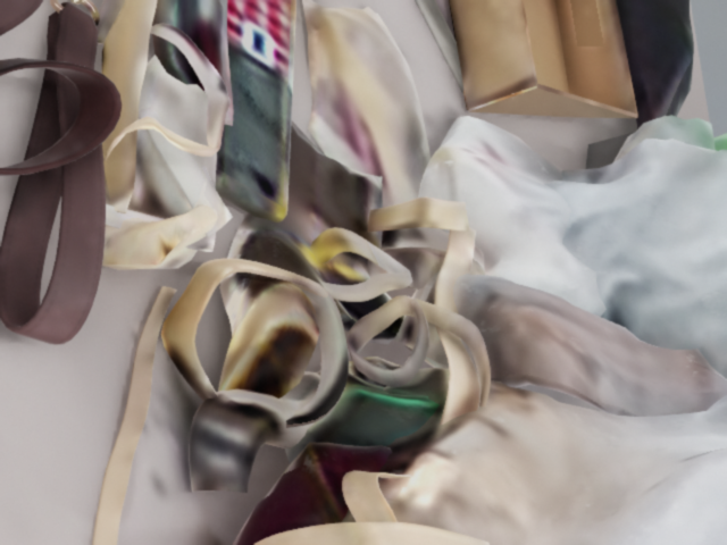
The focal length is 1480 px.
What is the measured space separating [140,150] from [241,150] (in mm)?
64

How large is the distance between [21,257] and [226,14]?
0.537ft

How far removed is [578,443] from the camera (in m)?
0.695

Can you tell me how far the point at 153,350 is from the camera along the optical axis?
62.0cm

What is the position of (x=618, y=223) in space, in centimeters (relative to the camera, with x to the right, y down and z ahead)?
(14.3, -2.8, 83.1)

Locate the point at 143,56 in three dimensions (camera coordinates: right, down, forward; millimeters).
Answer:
(-92, -90, 618)

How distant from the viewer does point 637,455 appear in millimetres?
687

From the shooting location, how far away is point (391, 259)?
2.413ft

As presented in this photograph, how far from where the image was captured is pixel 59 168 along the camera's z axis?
584mm

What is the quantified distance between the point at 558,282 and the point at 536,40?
25.4 cm

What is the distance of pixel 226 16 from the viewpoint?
0.666 metres

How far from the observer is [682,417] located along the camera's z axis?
28.72 inches

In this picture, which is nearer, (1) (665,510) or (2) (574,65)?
(1) (665,510)

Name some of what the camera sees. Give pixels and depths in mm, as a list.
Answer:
- brown loop strap [93,85]: 566 mm
- beige curved band [320,300]: 660 mm

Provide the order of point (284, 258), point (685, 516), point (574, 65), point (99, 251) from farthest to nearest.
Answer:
point (574, 65)
point (284, 258)
point (685, 516)
point (99, 251)

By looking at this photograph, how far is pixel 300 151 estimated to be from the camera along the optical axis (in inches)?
28.80

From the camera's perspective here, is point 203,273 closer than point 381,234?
Yes

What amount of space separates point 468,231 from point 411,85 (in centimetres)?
10.3
